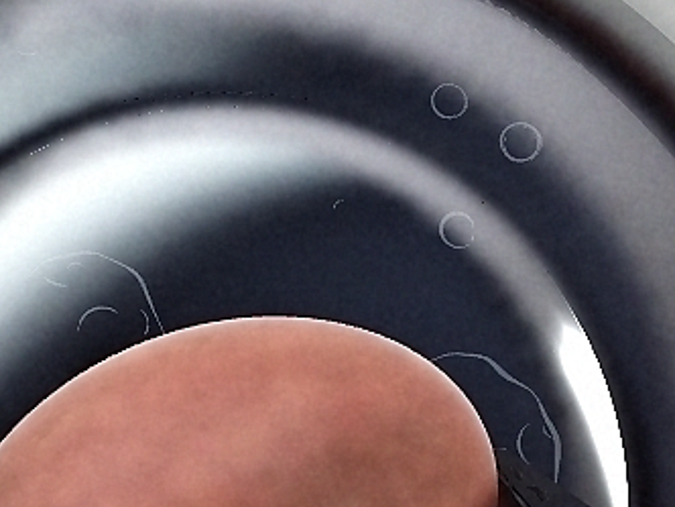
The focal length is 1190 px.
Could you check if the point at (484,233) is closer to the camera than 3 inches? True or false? False
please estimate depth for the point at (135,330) 7.1 inches
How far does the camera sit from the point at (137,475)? 4.2 inches
